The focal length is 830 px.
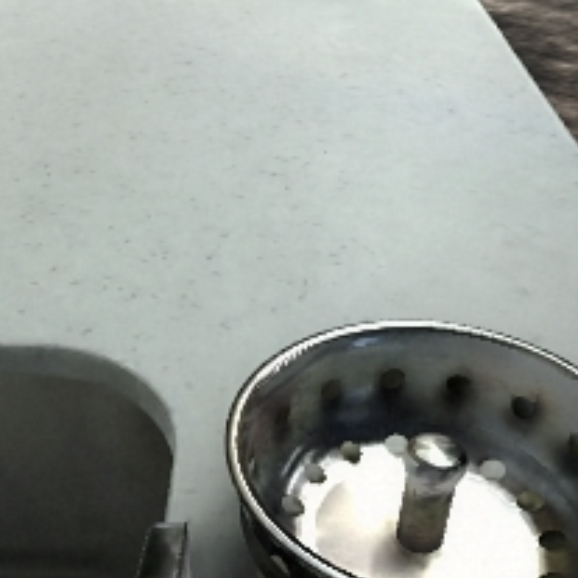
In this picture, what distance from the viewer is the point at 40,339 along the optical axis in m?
0.234

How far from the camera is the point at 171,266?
27.2 cm

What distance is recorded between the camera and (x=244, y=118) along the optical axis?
38.4 centimetres

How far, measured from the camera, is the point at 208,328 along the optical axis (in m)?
0.243

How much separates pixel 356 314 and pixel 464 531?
92mm

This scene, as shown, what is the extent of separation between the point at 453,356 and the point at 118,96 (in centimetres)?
26.4

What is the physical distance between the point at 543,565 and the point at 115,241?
177 millimetres

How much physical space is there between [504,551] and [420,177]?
0.194 m

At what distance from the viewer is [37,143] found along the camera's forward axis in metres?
0.353

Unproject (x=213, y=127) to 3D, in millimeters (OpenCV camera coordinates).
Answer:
(-34, -69, 374)

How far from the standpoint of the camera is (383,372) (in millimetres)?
194

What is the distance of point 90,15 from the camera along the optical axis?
20.39 inches

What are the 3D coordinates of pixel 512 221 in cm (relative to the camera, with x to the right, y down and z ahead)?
(7.9, -2.2, 30.7)

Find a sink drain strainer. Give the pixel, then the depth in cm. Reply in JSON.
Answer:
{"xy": [361, 509], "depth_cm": 17.7}

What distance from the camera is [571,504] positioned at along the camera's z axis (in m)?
0.175
